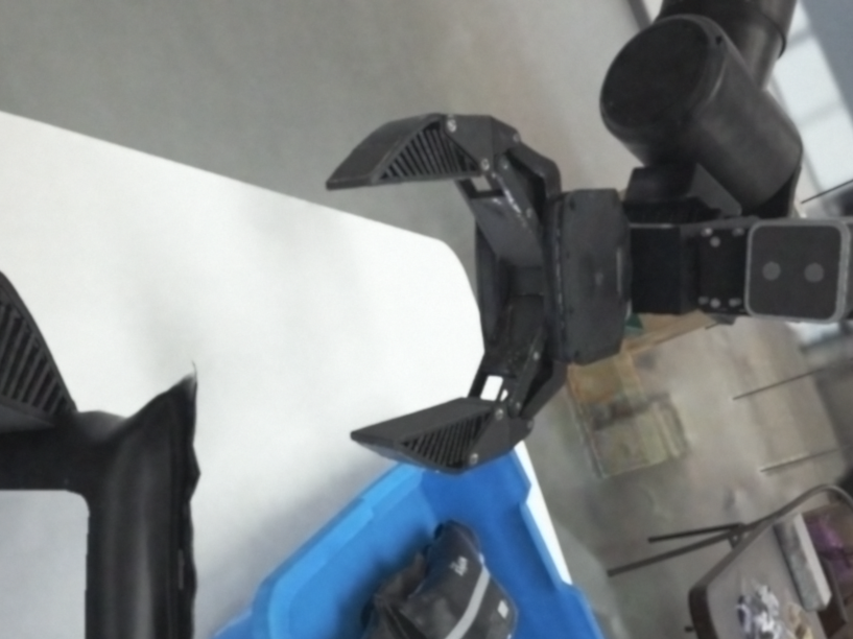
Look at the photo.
how far should the hand go to the side and up or down to be in front of the black packet at (x=467, y=600) -> Move 0.102 m right and 0.016 m down to align with the black packet at (x=467, y=600).
What's the along-axis gap between the gripper tips and the black packet at (x=467, y=600)? -> Approximately 0.370 m.
